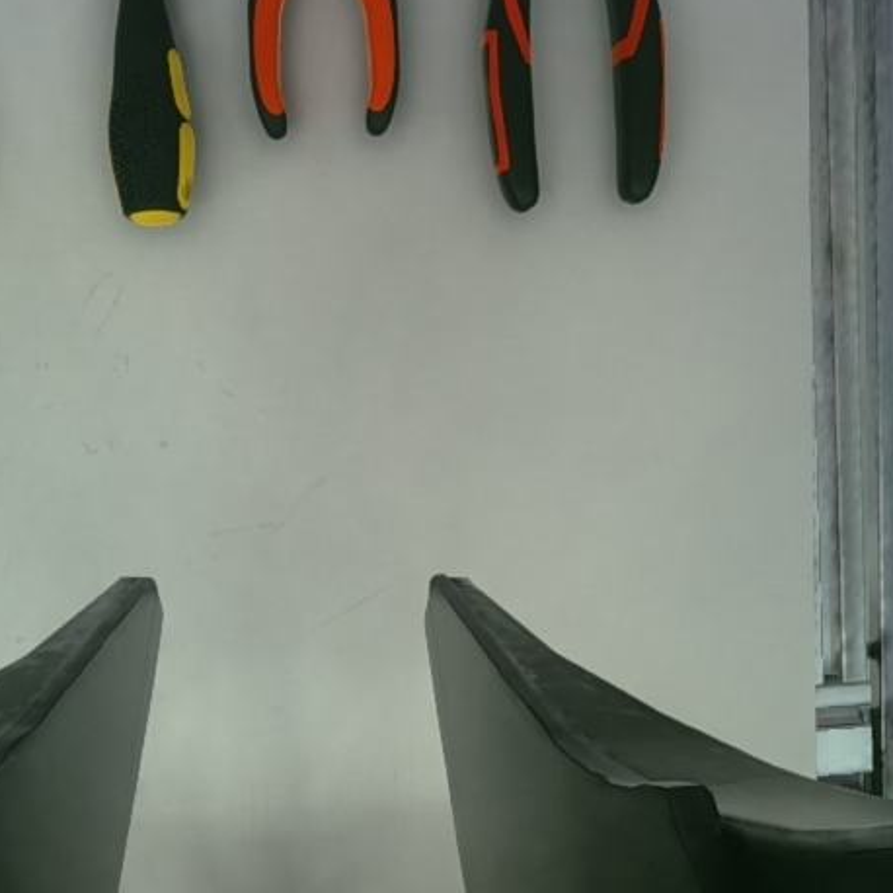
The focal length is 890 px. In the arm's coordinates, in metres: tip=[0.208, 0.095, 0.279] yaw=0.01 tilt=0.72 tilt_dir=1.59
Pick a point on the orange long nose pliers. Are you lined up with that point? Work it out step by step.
Orange long nose pliers: at (379, 39)
Where the gripper would land if lowered straight down: (304, 442)
Error right in the picture: about 0.027 m
Error up in the picture: about 0.149 m
Picture right, in the arm's axes = (cos(yaw), sin(yaw)) = (cos(0.01), sin(0.01)) = (1.000, 0.010)
Picture up, in the arm's axes = (-sin(yaw), cos(yaw)) = (-0.010, 1.000)
Move = error right * picture right + error up * picture up = 0.027 * (1.000, 0.010) + 0.149 * (-0.010, 1.000) = (0.026, 0.149) m
Target = tip + move = (0.208, 0.095) + (0.026, 0.149) = (0.234, 0.244) m
Length of the move = sqrt(0.026^2 + 0.149^2) = 0.151 m
Lined up (within 0.02 m)? 0.151 >= 0.02, so no
